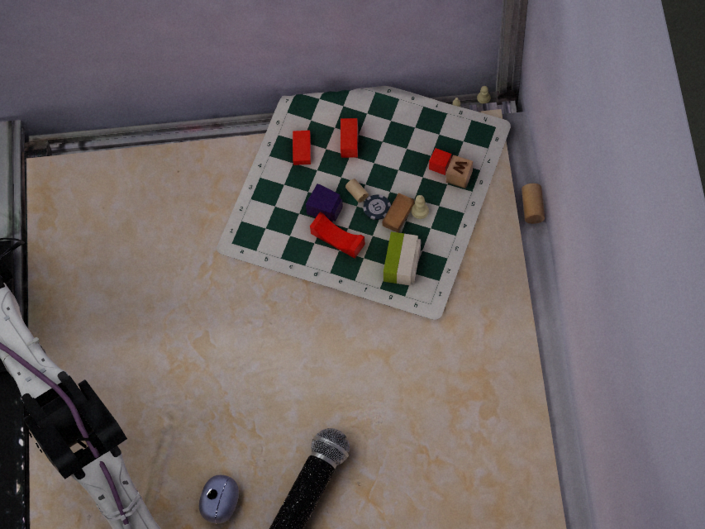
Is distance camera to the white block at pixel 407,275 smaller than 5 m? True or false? true
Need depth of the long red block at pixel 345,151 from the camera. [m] 2.42
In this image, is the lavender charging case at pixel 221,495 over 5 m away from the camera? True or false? false
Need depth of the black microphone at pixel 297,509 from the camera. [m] 2.17
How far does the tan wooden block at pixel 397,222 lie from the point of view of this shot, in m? 2.37
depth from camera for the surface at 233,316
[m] 2.34
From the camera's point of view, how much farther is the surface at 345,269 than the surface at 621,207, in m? 0.62
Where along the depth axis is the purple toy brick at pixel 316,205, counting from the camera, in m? 2.37
